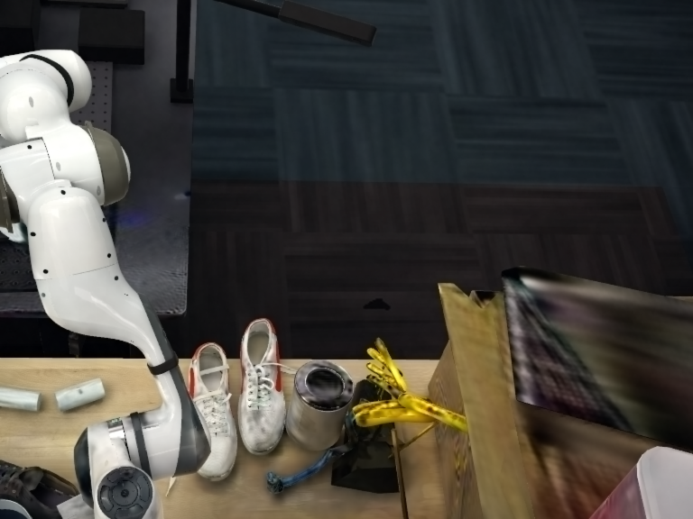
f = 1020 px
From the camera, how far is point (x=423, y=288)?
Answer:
It's 3.04 metres away.
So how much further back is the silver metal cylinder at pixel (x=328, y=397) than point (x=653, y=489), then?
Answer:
It's 0.53 metres deeper.
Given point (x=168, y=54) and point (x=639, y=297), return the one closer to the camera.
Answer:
Pretty sure it's point (x=639, y=297).
